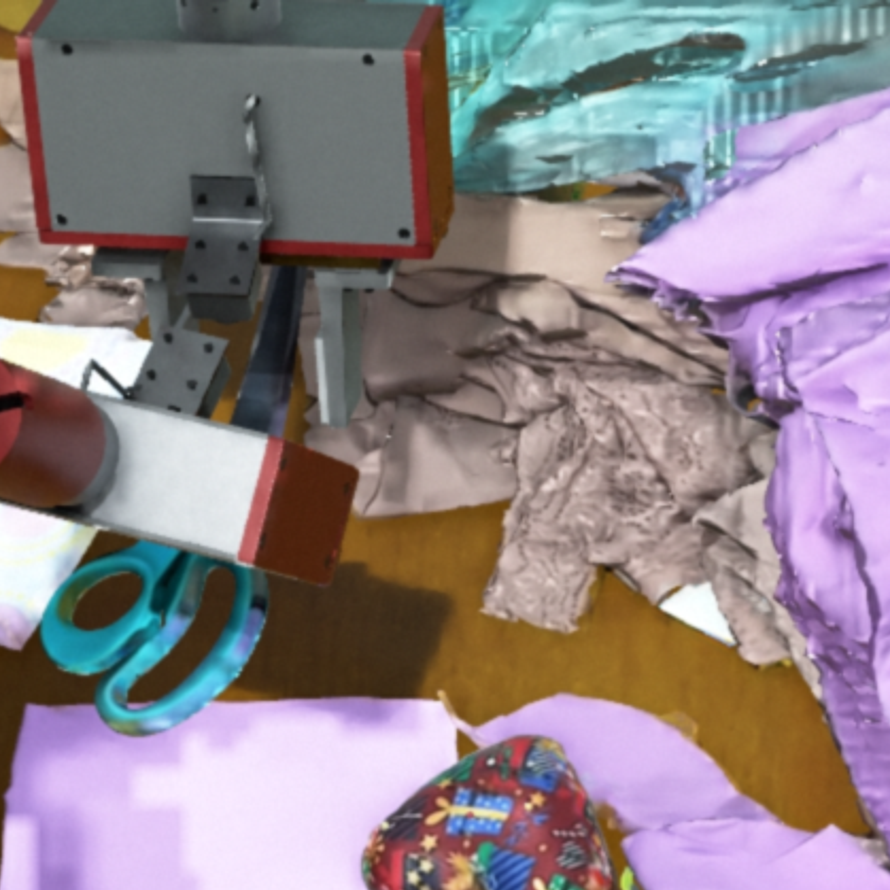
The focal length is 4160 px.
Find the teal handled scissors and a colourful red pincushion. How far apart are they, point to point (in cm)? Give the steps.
Teal handled scissors: at (173, 593), depth ≈ 153.5 cm
Colourful red pincushion: at (455, 857), depth ≈ 156.5 cm
Offset across the image ≈ 14.4 cm
Depth offset = 156.5 − 153.5 = 3.0 cm
Total distance = √(offset across the image² + depth offset²) = √(14.4² + 3.0²) = 14.7 cm
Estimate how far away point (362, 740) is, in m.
1.627
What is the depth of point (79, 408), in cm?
137.2
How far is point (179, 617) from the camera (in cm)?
153.0
